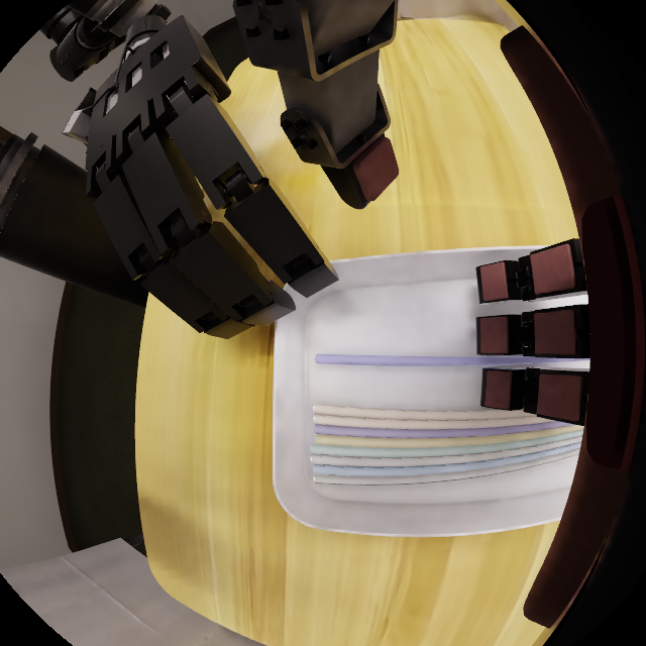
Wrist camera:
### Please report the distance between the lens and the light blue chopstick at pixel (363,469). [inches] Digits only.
7.6

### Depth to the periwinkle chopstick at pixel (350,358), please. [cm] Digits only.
21.5

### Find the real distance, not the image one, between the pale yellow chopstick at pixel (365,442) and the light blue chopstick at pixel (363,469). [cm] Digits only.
2.2

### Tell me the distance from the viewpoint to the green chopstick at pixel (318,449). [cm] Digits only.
20.8

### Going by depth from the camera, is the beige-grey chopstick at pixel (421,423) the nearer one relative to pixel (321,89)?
no

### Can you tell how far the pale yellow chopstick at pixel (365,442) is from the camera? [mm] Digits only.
198

